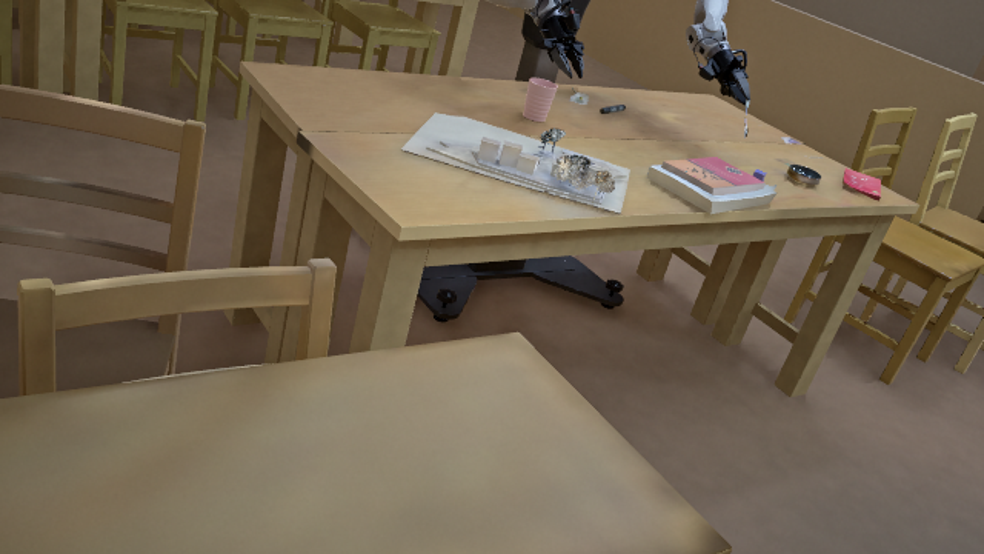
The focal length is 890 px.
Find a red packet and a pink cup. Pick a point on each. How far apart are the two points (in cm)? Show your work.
Red packet: pixel (867, 190), depth ≈ 264.1 cm
Pink cup: pixel (546, 93), depth ≈ 238.8 cm
Offset across the image ≈ 100.1 cm
Depth offset = 264.1 - 238.8 = 25.3 cm
Distance = sqrt(offset across the image^2 + depth offset^2) = sqrt(100.1^2 + 25.3^2) = 103.2 cm
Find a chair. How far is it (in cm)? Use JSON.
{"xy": [921, 259], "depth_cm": 311.9}
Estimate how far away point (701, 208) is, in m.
2.144
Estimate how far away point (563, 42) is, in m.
2.311
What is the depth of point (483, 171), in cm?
198.6
